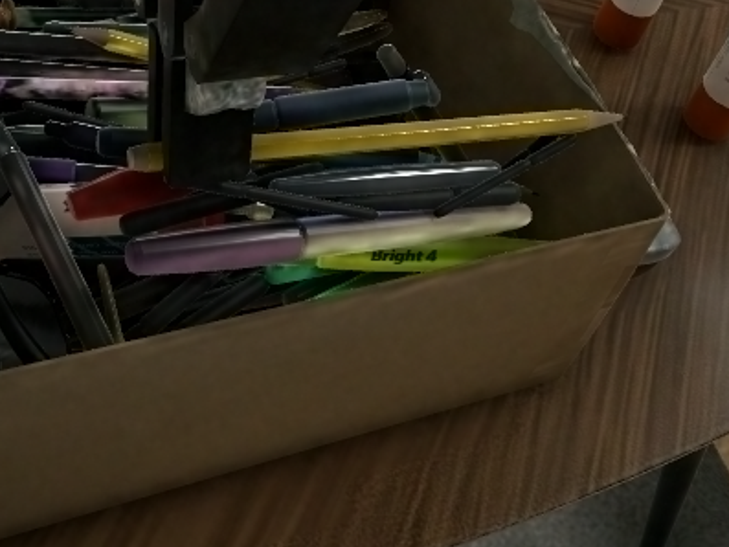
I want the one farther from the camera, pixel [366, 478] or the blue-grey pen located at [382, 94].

pixel [366, 478]

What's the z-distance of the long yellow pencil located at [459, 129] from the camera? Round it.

0.33 metres

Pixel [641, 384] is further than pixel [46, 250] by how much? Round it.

0.09 metres

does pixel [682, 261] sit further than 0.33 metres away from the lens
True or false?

true

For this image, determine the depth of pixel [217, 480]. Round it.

0.41 metres

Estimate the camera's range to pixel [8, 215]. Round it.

0.39 metres

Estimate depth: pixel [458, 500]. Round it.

0.42 metres

